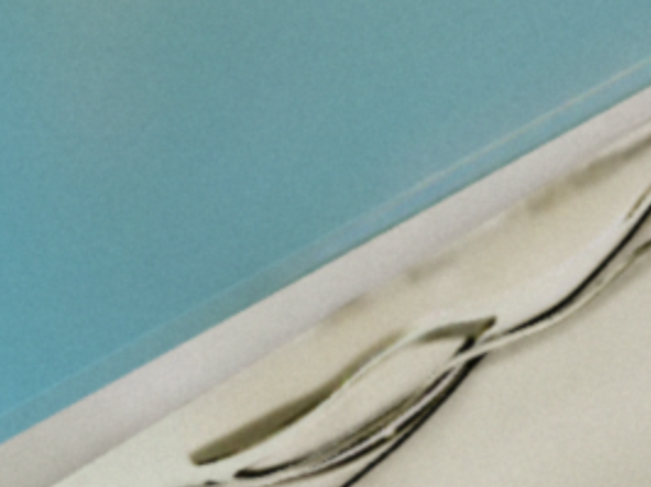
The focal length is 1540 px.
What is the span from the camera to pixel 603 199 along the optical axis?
0.927 m

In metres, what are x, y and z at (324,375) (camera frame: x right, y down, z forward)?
(0.000, 0.081, 0.953)

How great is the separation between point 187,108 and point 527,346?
0.429m

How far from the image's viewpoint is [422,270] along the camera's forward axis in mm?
953

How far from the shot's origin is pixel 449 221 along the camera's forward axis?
3.038 ft

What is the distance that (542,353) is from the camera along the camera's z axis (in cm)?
91.0

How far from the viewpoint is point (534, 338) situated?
914 mm

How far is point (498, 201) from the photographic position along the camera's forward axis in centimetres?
93.3

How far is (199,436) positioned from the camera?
96.8 cm

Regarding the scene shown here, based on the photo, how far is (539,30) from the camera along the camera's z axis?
49.9cm

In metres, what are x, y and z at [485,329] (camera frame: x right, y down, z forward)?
(0.096, 0.052, 0.927)

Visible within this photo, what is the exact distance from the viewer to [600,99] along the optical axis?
1.621ft

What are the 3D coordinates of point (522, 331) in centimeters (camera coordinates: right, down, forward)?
(11.6, 5.2, 90.5)
